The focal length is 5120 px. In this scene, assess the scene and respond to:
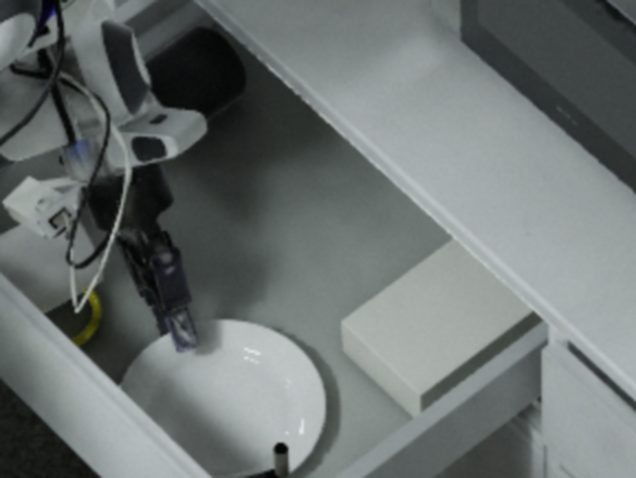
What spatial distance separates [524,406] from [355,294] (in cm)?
19.2

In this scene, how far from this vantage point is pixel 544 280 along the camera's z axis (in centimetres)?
442.9

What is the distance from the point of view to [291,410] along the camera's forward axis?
458.6 centimetres

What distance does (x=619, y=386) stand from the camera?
14.591ft

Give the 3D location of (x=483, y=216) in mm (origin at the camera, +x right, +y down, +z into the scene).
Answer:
(144, -19, 4469)

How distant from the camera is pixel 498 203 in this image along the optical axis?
176.26 inches

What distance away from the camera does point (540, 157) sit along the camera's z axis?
14.776ft

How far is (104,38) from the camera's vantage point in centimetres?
442.2

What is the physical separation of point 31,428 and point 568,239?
1127 mm

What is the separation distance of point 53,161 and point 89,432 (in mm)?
332

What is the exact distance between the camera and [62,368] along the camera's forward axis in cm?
449.3

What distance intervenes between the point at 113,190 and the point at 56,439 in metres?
0.927

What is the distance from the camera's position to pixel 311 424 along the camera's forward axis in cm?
456.4

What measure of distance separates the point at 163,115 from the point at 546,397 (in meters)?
0.420

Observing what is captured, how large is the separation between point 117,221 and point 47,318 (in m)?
0.200

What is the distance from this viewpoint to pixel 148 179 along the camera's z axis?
4543 mm

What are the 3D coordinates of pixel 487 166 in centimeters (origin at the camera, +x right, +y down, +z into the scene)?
(14.9, -6.4, 450.0)

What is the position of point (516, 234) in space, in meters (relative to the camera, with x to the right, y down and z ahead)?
(0.172, -0.004, 4.458)
